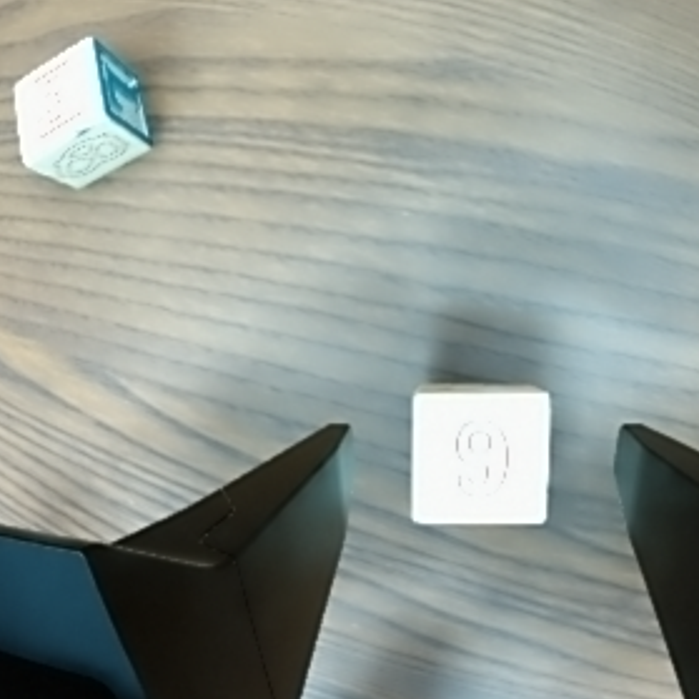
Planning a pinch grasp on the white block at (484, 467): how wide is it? Approximately 30 millimeters.
